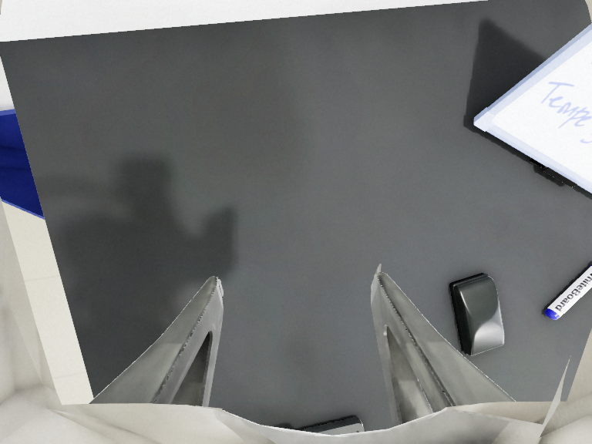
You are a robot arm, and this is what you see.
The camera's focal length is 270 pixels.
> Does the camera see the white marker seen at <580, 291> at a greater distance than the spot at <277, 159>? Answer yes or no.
yes
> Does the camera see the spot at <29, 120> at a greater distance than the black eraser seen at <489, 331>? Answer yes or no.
no
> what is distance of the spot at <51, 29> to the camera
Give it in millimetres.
about 280 mm
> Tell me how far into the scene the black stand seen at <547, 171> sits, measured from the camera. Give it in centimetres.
about 36.3 cm
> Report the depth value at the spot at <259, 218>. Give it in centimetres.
about 34.1 cm
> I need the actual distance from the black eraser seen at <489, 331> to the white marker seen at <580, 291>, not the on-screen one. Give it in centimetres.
about 15.2 cm
